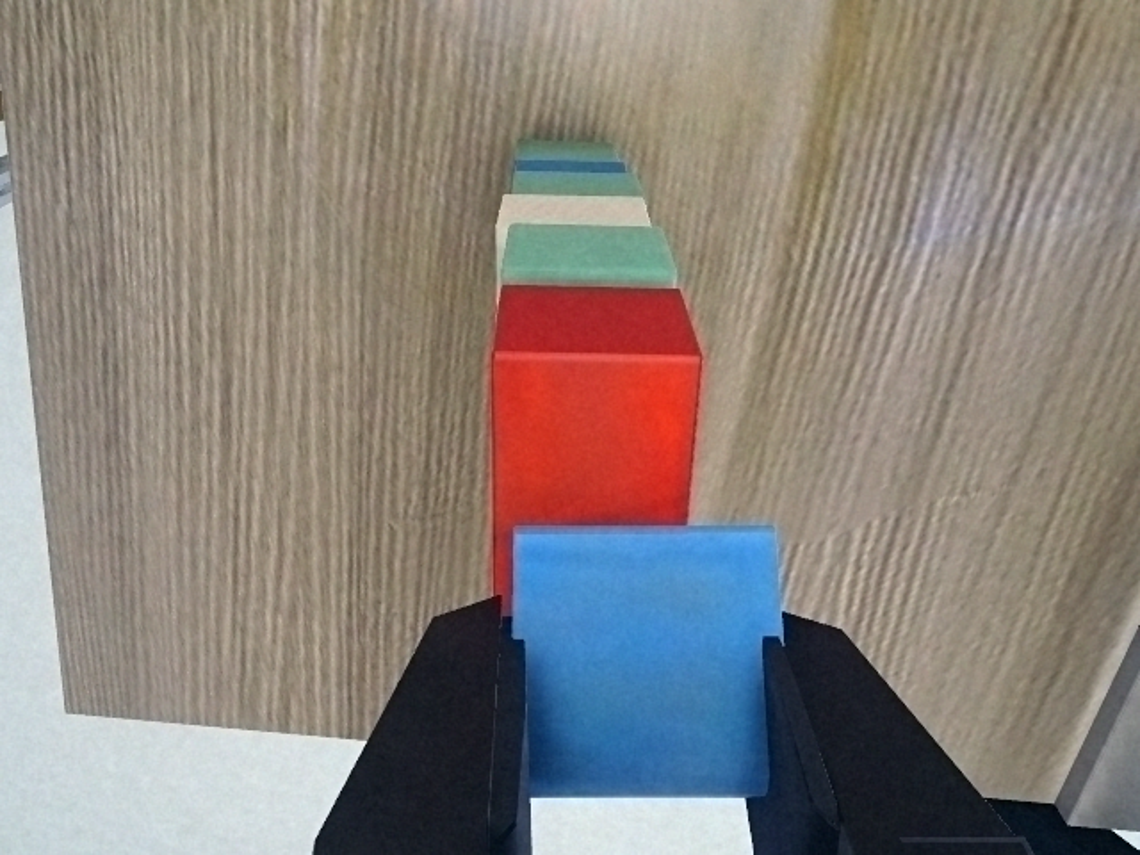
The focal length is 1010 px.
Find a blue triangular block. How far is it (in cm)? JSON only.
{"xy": [611, 633], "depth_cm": 10.9}
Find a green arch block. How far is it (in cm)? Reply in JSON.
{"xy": [590, 243], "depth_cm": 17.9}
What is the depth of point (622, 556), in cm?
11.1
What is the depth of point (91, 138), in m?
0.298
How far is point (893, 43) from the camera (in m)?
0.291
